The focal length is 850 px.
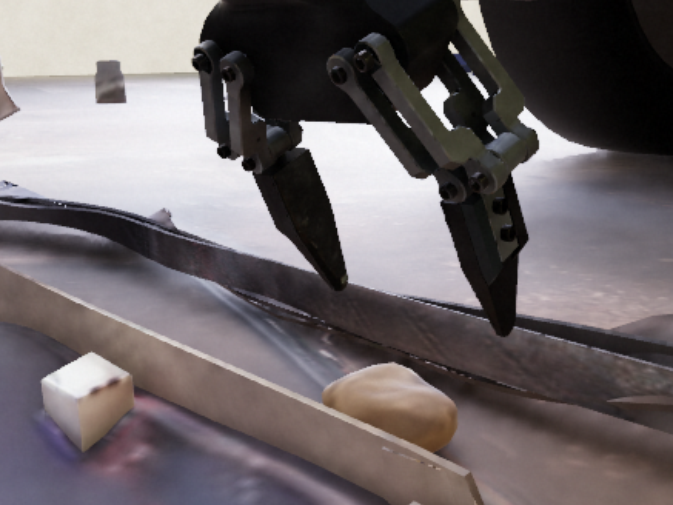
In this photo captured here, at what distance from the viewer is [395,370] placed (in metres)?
0.344

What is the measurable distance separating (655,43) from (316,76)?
3.173ft

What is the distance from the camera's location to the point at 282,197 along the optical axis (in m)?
0.315

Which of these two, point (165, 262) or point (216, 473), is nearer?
point (216, 473)

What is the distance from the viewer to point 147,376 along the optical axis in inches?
12.56

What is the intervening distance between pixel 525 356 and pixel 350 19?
0.563ft

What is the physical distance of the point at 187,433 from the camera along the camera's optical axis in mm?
291

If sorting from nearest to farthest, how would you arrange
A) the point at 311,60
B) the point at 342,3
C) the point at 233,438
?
the point at 342,3
the point at 311,60
the point at 233,438

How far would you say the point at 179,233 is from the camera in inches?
21.61

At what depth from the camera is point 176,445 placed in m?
0.287

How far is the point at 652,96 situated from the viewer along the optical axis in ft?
3.509

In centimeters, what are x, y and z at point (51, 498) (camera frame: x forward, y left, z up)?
(27.8, 9.2, -7.9)

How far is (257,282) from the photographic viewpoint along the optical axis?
477 mm

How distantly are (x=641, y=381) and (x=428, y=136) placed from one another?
0.142 metres

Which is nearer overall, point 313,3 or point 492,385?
point 313,3

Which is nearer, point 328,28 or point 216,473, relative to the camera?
point 328,28

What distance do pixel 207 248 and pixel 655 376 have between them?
286 mm

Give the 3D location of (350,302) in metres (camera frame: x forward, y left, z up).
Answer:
(0.418, -0.007, -0.025)

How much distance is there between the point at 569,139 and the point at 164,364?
1.022 m

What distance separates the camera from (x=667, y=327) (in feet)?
1.041

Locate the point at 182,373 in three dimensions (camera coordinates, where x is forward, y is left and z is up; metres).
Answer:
(0.299, 0.054, -0.042)

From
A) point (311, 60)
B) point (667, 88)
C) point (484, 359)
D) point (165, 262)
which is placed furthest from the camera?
point (667, 88)

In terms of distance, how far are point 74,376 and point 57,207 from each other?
0.348 meters
